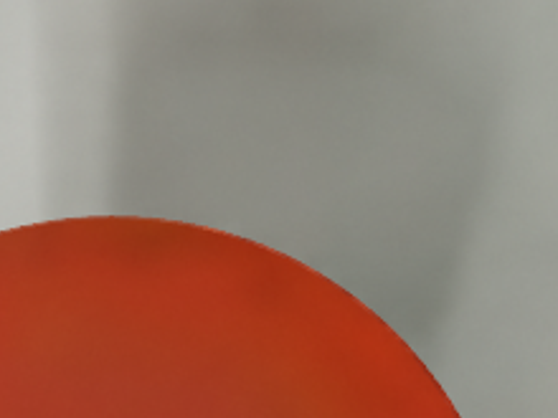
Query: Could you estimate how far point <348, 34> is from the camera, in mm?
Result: That's 161 mm.
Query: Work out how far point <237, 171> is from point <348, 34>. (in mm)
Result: About 25 mm, straight-line.
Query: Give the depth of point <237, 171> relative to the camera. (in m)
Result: I'd say 0.176 m.
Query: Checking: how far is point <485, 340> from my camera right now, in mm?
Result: The depth is 200 mm.
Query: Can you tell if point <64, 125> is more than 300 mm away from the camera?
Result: Nope.
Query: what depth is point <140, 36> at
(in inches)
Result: I'd say 6.3 in.
